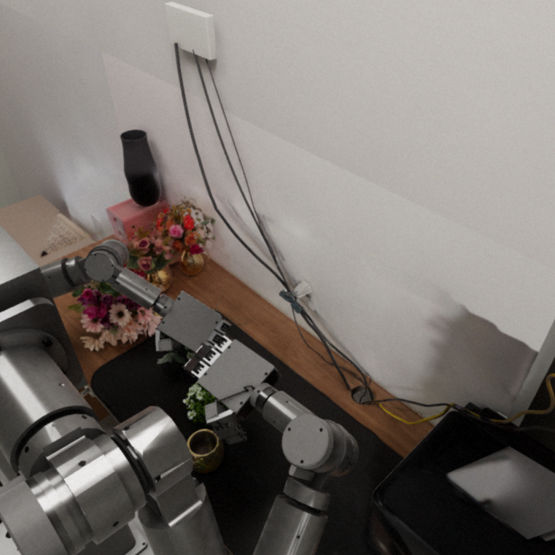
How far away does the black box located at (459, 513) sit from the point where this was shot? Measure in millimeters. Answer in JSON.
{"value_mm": 805}
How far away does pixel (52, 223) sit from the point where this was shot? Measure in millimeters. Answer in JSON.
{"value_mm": 2446}
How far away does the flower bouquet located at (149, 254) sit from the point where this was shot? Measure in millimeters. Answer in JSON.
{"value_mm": 1367}
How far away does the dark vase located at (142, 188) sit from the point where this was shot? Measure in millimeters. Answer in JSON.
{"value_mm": 1577}
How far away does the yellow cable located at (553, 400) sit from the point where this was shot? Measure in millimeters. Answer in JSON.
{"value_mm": 847}
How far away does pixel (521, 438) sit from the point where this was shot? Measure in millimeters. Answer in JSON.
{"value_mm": 901}
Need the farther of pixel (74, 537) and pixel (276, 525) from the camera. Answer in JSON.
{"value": "pixel (276, 525)"}
